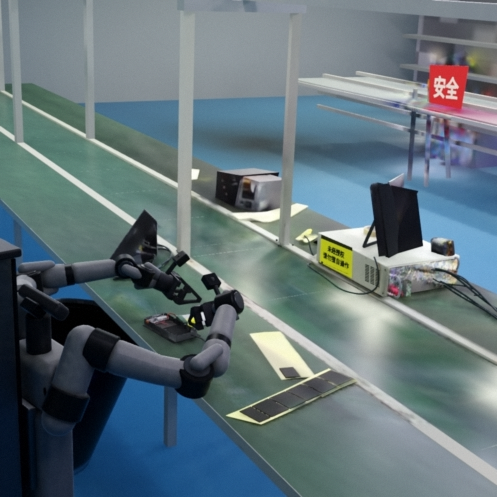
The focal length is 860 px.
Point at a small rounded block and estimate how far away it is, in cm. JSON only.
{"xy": [437, 245], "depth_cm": 300.0}
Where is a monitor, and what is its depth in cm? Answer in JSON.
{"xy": [389, 203], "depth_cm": 296.0}
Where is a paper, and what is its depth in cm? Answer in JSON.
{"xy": [275, 215], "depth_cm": 385.4}
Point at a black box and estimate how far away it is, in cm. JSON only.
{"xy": [227, 188], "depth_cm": 402.1}
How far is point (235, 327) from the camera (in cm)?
261.8
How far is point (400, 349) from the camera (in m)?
2.530
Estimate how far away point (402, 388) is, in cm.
229.0
